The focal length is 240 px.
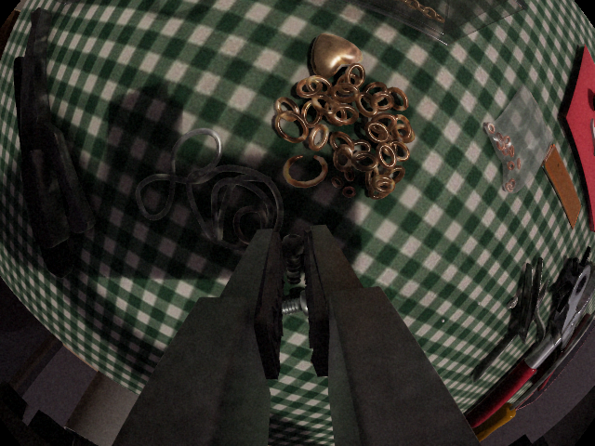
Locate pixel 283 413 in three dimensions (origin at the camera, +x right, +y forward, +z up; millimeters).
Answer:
(-10, 135, -133)

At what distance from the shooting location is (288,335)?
109 millimetres

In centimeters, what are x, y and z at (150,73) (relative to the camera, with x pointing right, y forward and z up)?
(-5.7, 7.0, 5.8)

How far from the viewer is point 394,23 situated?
66mm

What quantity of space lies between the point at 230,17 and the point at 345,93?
5.2 centimetres

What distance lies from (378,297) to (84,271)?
14.7 centimetres

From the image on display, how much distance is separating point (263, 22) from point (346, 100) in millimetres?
43

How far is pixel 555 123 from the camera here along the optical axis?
0.075m

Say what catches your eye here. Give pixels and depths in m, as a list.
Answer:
- small screw [294,276]: 0.071 m
- orange strip [563,188]: 0.085 m
- small clear plastic bag [511,133]: 0.074 m
- red handled hole punch pliers [482,411]: 0.145 m
- coiled silver cord [217,229]: 0.088 m

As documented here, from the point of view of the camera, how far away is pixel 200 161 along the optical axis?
0.083 metres

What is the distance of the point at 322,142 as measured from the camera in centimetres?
8.0

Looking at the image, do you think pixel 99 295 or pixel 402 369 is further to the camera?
pixel 99 295

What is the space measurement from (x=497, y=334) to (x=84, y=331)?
29.3cm

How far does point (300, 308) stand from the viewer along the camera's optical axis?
9.5cm

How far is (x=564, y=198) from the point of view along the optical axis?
0.285 ft

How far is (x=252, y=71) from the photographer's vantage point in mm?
73

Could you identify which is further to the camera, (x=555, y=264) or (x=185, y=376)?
(x=555, y=264)

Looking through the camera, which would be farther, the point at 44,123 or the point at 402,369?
the point at 44,123
